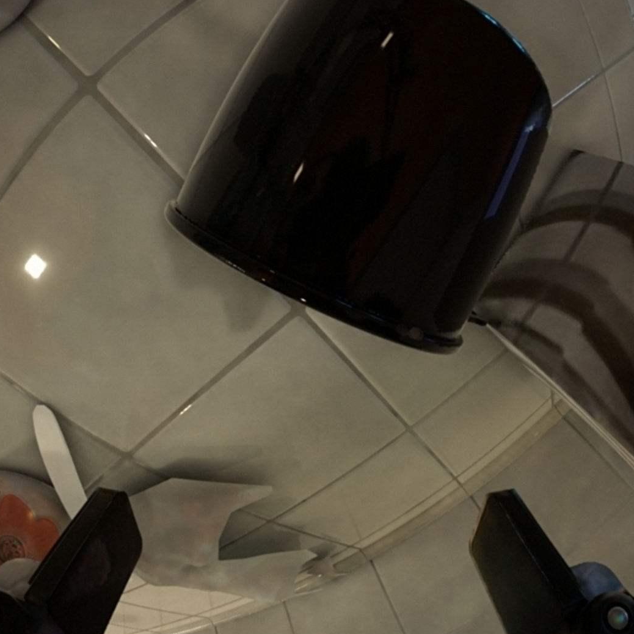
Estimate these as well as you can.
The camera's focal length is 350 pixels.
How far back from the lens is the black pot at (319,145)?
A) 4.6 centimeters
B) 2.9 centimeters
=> A
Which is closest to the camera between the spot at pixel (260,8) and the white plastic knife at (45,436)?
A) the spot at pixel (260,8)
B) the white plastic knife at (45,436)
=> A
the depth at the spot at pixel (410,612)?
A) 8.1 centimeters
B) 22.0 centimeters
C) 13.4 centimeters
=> B
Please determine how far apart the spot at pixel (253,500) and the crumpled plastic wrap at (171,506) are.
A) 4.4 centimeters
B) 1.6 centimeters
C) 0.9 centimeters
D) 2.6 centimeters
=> A
